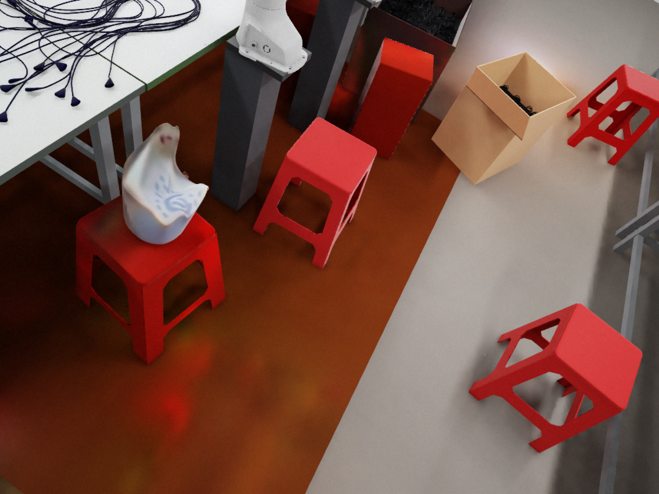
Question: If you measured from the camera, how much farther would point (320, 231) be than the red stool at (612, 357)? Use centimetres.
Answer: Roughly 51 cm.

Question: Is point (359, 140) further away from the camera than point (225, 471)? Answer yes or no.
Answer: Yes.

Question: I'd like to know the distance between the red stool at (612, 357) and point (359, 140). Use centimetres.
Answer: Estimated: 115 cm.

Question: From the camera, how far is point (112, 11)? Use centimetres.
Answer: Around 132 cm.

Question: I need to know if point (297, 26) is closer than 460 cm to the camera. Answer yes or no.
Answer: Yes.

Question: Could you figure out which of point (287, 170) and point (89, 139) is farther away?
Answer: Probably point (89, 139).

